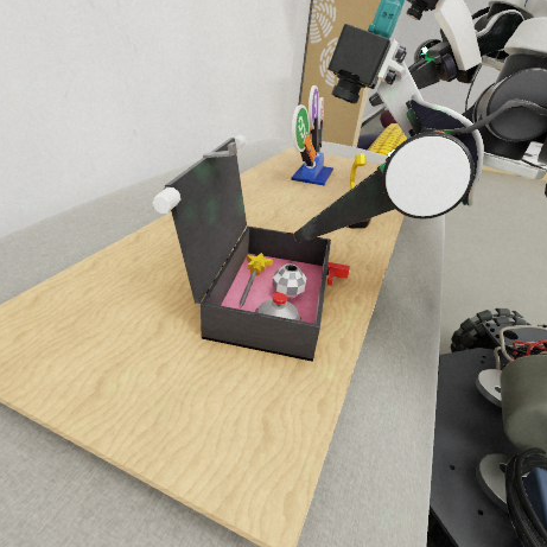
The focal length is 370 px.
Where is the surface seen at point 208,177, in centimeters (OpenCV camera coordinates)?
(-4.8, -7.0, 26.7)

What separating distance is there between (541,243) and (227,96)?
4.084 ft

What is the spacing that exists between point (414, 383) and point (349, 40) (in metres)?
0.281

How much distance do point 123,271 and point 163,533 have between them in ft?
0.722

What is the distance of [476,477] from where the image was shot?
439 mm

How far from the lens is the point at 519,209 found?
5.575 ft

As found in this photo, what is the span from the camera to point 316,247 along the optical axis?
14.27 inches

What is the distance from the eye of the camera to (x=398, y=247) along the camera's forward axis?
50.9 cm

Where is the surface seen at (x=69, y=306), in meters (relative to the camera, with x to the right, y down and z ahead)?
(-0.163, 0.027, 0.288)

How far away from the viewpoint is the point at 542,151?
0.207 m

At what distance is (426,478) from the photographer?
0.293 meters

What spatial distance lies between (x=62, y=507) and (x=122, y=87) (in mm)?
715

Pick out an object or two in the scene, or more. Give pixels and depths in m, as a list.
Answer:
- case (215, 210): 0.281 m
- checkered ball (293, 278): 0.303 m
- stand (322, 173): 0.633 m
- star-tipped rod (255, 268): 0.340 m
- number eight disc (301, 121): 0.526 m

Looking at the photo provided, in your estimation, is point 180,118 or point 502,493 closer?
point 502,493

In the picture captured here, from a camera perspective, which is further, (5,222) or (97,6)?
(97,6)

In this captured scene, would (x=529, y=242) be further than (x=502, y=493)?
Yes

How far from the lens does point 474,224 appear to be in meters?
1.493

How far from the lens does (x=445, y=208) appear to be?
17.9 centimetres
